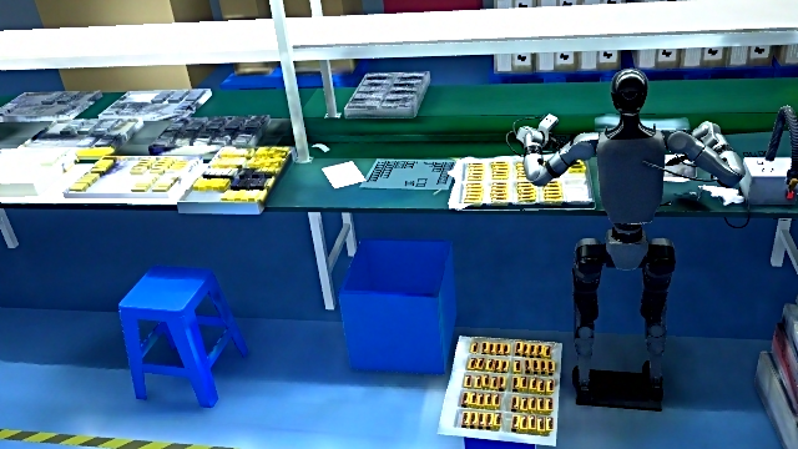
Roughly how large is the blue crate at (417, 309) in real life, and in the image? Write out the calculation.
Real size: about 55.9 cm
Opposite edges: (395, 371), (398, 239)
Size in the image = sqrt((398 - 395)^2 + (371 - 239)^2) = 132 px
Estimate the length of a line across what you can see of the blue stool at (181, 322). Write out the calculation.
Real size: about 53.4 cm
Opposite edges: (171, 267), (195, 396)
Size in the image = sqrt((195 - 171)^2 + (396 - 267)^2) = 131 px
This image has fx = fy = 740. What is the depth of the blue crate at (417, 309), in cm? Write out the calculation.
Depth = focal length * real size / size in the image = 740 * 55.9 / 132 = 313.4 cm
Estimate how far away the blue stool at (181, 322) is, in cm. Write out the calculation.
Depth = focal length * real size / size in the image = 740 * 53.4 / 131 = 301.6 cm
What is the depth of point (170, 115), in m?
3.649
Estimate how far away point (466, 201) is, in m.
2.654
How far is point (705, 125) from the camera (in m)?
2.401
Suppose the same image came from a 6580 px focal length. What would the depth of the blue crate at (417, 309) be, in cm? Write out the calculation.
Depth = focal length * real size / size in the image = 6580 * 55.9 / 132 = 2786.5 cm
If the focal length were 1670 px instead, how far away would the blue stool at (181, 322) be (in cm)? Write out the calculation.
Depth = focal length * real size / size in the image = 1670 * 53.4 / 131 = 680.7 cm
